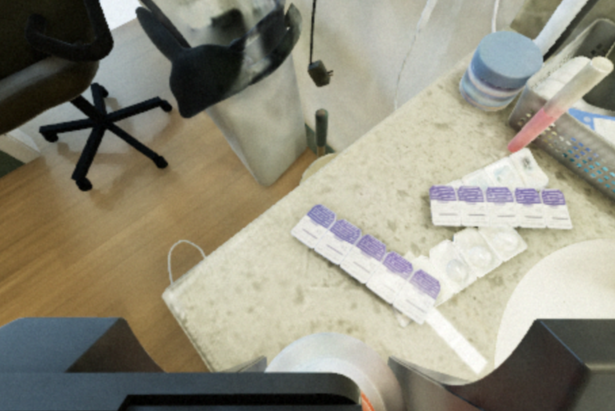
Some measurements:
Q: Robot: what's my move to the grey basket at (565, 124) in my own frame, on all axes?
A: right 23.9 cm, up 10.2 cm, forward 18.6 cm B: left 23.9 cm, up 10.2 cm, forward 18.6 cm C: left 23.9 cm, down 10.2 cm, forward 18.6 cm D: right 23.9 cm, down 10.2 cm, forward 18.6 cm
A: A: right 23.9 cm, up 10.2 cm, forward 18.6 cm
Q: Robot: what's my move to the jar at (486, 91) in my own frame, on all axes?
A: right 18.3 cm, down 13.2 cm, forward 24.3 cm B: left 18.3 cm, up 13.2 cm, forward 24.3 cm C: left 18.3 cm, down 13.2 cm, forward 24.3 cm D: right 18.3 cm, up 13.2 cm, forward 24.3 cm
A: D: right 18.3 cm, up 13.2 cm, forward 24.3 cm
